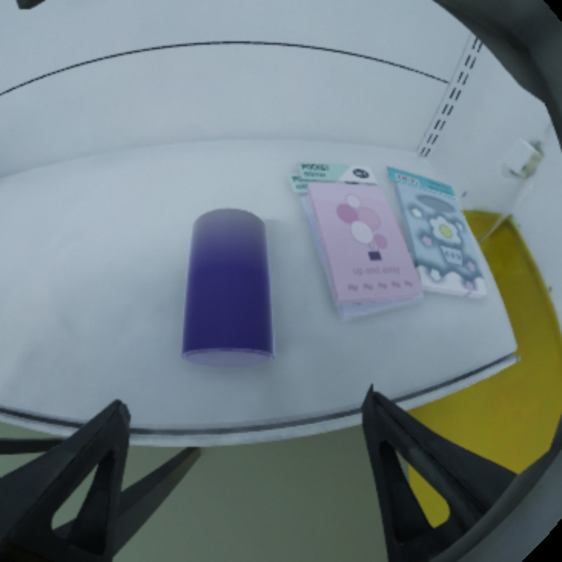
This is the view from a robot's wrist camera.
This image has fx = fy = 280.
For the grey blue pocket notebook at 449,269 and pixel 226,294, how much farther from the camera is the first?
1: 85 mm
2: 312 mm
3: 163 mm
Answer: 1
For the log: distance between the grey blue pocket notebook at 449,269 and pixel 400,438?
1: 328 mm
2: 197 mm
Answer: 2
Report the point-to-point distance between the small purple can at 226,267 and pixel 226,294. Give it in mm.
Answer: 15 mm
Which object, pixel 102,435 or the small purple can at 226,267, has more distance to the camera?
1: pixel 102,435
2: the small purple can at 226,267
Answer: 2
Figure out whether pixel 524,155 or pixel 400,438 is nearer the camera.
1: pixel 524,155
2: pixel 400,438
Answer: 2
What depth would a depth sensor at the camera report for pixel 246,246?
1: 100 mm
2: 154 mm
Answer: 2
